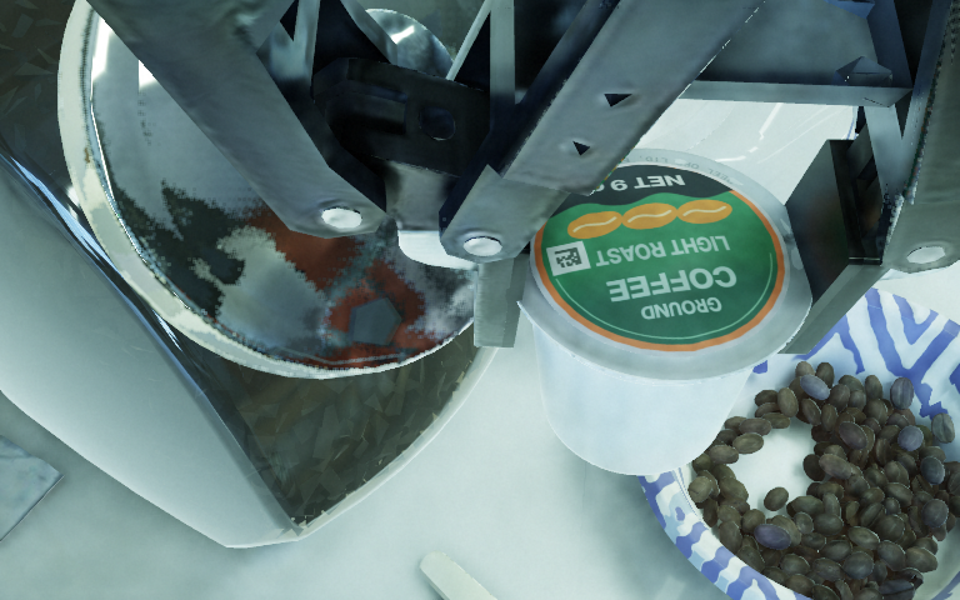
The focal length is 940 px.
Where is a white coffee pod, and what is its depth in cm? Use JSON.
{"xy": [640, 288], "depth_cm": 14.6}
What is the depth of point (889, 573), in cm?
32.3
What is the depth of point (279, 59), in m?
0.097
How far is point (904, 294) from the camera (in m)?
0.420
